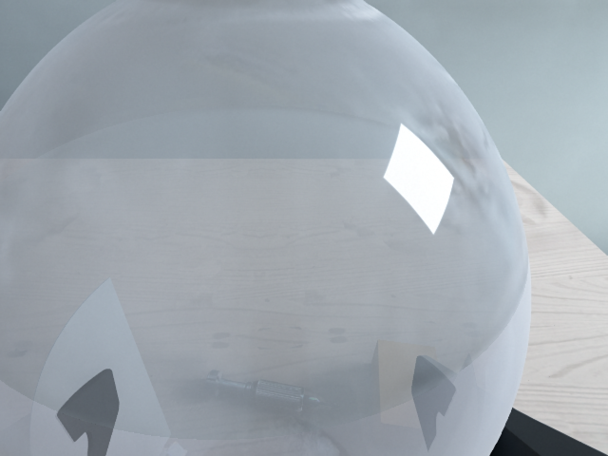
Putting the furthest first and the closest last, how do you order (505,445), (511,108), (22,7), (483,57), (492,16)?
(511,108), (483,57), (492,16), (22,7), (505,445)

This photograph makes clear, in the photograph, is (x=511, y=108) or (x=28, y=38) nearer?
(x=28, y=38)

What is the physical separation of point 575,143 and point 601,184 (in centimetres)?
21.1

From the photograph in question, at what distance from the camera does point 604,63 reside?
0.898m

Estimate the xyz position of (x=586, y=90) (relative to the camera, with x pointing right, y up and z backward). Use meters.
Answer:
(0.728, 0.353, -0.938)

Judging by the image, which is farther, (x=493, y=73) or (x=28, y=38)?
(x=493, y=73)

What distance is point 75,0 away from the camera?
735 millimetres

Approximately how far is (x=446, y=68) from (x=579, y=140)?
0.475 meters

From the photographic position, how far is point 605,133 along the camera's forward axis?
3.344ft

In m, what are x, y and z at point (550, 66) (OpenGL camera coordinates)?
(0.603, 0.396, -0.891)

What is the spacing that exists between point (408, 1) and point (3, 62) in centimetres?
88.7

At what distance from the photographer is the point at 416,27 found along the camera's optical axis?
0.814m

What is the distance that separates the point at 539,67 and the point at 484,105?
0.141 meters

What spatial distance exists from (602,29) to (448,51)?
361 mm

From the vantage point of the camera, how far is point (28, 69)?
0.806 meters

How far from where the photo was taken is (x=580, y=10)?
2.693 feet

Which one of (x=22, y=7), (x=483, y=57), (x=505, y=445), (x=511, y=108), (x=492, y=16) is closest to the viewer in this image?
(x=505, y=445)

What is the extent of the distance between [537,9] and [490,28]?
10.2 cm

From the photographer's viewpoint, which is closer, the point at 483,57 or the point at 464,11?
the point at 464,11

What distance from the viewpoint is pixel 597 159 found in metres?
1.070

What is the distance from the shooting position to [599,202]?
117.4 cm

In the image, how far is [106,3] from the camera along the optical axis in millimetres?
742

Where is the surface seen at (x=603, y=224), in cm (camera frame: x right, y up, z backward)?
(101.7, 1.1, -123.5)
